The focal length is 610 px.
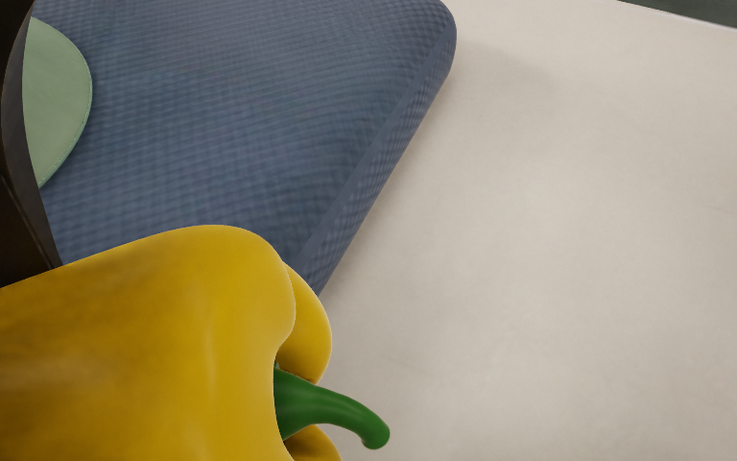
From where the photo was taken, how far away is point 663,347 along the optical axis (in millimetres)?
258

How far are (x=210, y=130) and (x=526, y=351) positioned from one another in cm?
16.3

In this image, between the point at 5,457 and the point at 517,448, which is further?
the point at 517,448

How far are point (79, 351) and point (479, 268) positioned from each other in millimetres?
204

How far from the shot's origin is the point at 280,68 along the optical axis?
293 mm

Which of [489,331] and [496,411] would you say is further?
[489,331]

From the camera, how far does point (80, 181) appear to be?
238 mm

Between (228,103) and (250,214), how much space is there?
6.9cm

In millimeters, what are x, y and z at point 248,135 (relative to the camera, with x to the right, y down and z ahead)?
(-51, -40, 259)

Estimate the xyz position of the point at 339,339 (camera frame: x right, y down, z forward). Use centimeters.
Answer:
(-1.2, 4.5, 25.4)

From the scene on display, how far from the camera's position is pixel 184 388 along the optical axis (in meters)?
0.100

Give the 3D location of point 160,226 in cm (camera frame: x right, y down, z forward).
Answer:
(-7.6, -0.2, 22.4)

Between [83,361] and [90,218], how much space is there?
136mm

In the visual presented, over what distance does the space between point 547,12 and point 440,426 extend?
328 mm

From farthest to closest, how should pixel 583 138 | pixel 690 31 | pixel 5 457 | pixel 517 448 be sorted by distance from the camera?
pixel 690 31 > pixel 583 138 > pixel 517 448 > pixel 5 457

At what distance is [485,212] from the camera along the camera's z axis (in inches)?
12.03

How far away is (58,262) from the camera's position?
15.6 centimetres

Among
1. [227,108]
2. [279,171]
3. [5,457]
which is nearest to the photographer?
[5,457]

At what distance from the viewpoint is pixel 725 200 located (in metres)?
0.319

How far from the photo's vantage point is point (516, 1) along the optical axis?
0.449 m

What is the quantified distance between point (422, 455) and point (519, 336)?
68mm

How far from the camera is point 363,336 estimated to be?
0.255 meters

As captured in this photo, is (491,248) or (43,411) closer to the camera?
(43,411)
